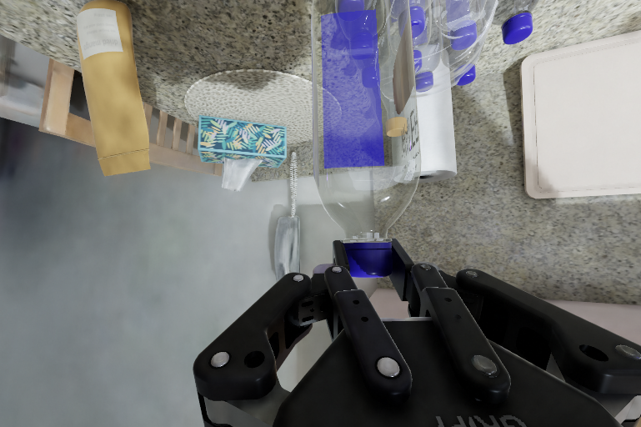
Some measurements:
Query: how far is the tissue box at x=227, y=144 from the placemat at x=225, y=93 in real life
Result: 0.142 m
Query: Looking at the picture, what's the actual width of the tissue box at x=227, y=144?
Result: 0.102 m
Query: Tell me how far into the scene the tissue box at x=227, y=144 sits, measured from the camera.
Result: 0.665 m
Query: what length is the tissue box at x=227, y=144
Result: 0.227 m
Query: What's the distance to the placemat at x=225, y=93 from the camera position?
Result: 0.555 m
